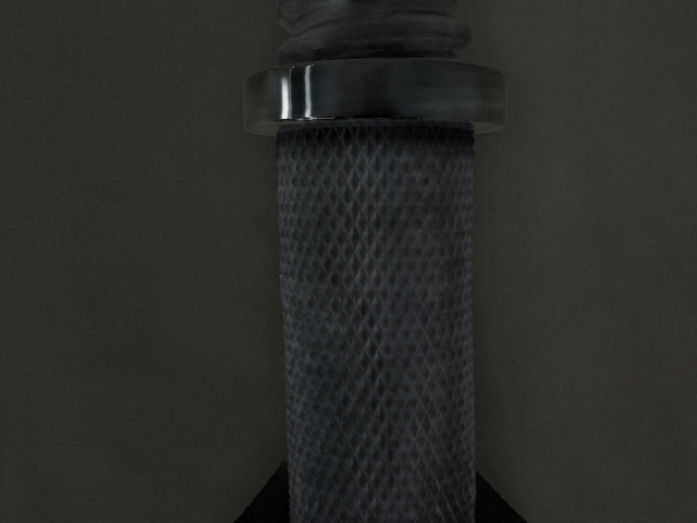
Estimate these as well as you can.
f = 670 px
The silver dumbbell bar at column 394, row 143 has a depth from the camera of 7.5 cm.
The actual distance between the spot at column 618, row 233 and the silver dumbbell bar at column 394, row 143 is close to 7.5 cm.
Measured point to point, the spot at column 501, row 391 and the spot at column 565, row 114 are 5.7 cm apart.
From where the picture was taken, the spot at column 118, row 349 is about 14.0 cm away.
